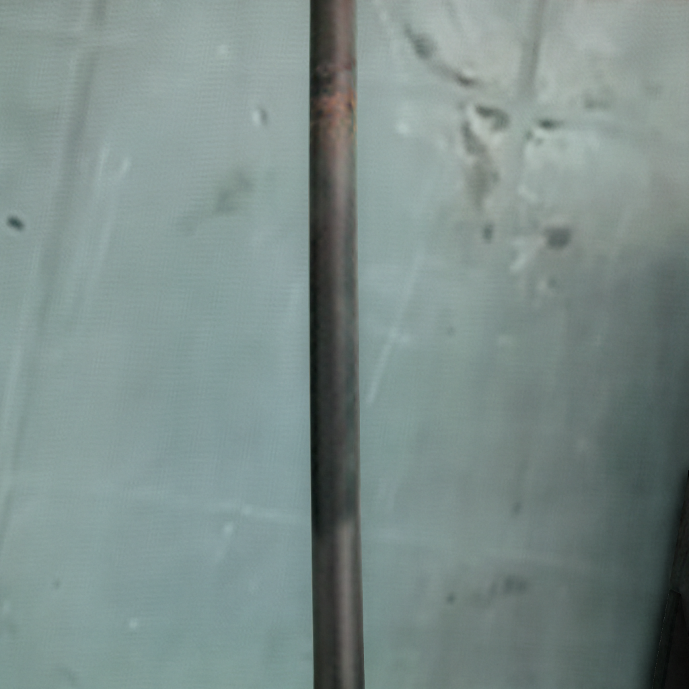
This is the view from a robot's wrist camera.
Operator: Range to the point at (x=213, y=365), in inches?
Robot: Approximately 6.0 inches
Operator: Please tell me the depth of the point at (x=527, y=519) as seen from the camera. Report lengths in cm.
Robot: Approximately 15.5 centimeters
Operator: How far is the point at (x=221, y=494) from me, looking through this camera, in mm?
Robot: Approximately 151 millimeters
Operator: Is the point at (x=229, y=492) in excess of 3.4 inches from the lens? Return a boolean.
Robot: True
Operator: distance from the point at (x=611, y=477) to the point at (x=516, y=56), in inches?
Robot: Approximately 4.0 inches
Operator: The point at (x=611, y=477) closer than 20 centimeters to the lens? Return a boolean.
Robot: True
